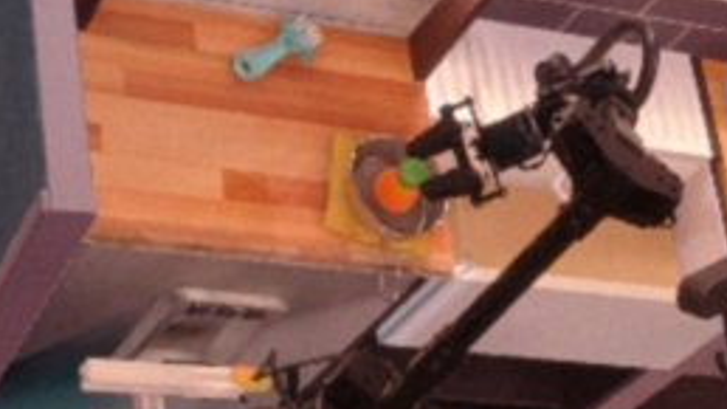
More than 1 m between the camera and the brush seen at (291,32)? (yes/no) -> Yes.
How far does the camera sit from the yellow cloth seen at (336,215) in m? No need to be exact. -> 1.8 m.
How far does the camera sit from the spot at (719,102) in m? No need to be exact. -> 2.1 m.
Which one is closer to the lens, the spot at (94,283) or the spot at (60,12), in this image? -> The spot at (60,12).
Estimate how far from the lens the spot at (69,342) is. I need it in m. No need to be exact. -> 1.9 m.
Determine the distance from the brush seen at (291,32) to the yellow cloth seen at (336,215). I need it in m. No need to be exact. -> 0.2 m.
